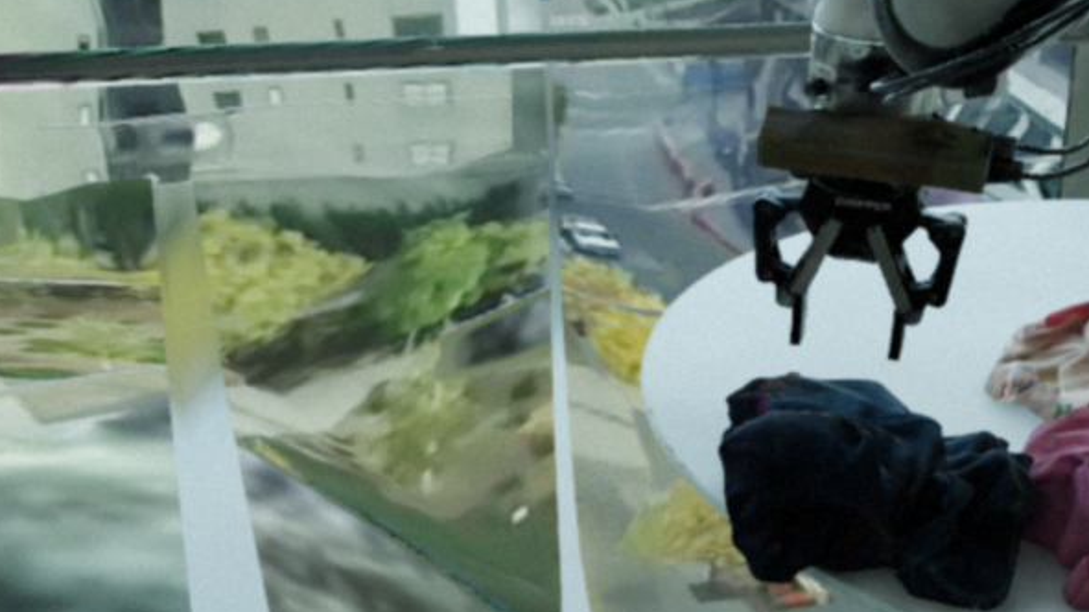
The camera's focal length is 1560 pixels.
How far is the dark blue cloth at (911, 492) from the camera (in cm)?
104.3
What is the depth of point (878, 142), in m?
0.913
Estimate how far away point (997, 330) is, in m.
1.420
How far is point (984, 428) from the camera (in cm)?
122.8
